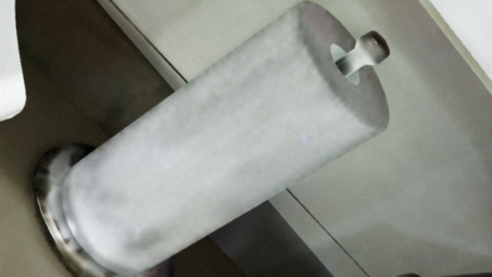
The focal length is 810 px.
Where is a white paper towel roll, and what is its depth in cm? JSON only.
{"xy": [275, 85], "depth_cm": 64.7}
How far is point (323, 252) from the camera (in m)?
0.963
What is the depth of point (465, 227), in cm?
90.7
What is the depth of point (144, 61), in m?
0.872
